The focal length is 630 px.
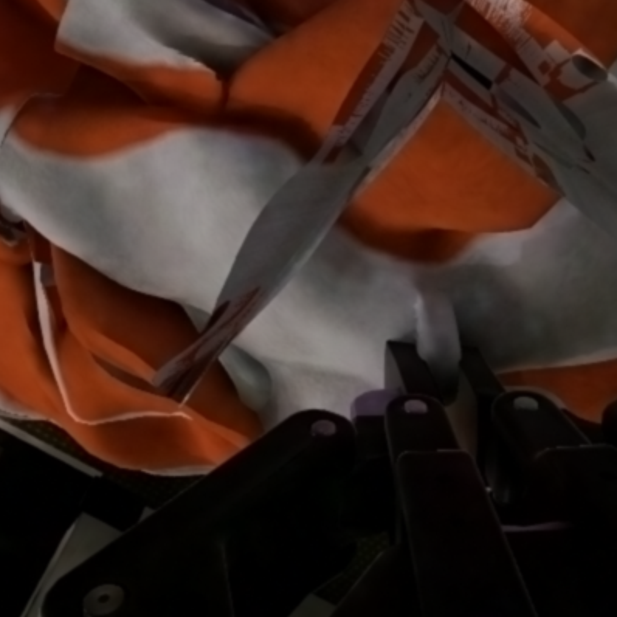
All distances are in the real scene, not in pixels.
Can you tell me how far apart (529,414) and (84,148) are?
154 millimetres

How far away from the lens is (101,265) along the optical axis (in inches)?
8.15

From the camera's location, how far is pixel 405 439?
112 millimetres

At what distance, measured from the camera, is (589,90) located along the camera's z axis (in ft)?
0.452

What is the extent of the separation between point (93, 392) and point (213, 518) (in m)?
0.155

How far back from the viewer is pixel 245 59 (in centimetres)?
16.7

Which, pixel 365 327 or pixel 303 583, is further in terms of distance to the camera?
pixel 365 327

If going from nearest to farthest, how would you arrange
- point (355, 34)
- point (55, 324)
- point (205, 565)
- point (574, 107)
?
point (205, 565) → point (355, 34) → point (574, 107) → point (55, 324)

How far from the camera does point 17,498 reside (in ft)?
5.446

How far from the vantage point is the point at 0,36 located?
0.760 feet

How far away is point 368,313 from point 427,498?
75mm

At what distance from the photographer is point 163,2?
0.161m

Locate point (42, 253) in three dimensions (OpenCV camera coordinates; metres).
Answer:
(-0.098, -0.021, 0.232)

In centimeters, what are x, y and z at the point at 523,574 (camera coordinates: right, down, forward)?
(2.8, 3.4, 8.5)

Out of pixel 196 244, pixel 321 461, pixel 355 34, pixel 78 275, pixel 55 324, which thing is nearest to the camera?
pixel 321 461

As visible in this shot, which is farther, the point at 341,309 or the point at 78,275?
the point at 78,275

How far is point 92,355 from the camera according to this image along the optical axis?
22.1 centimetres

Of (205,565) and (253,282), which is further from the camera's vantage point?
(253,282)

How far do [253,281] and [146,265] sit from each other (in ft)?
0.117

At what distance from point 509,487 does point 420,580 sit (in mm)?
54

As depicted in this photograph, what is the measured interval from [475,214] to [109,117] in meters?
0.117

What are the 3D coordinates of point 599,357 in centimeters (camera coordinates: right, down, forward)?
(7.1, 1.2, 15.4)

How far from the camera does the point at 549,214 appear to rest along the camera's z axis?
0.433 feet
